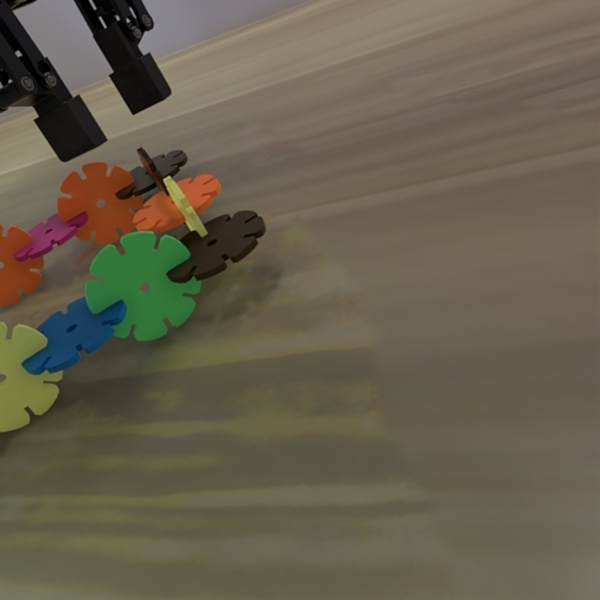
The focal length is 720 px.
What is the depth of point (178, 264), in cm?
20.4
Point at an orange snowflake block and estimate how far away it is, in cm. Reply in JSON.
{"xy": [98, 220], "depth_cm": 28.1}
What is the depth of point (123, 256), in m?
0.198
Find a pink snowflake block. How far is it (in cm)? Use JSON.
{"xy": [65, 229], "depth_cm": 26.8}
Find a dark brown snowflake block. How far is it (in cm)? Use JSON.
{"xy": [219, 249], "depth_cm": 20.1}
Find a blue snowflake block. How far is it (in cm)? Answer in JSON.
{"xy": [62, 349], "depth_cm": 19.1}
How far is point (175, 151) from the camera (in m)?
0.289
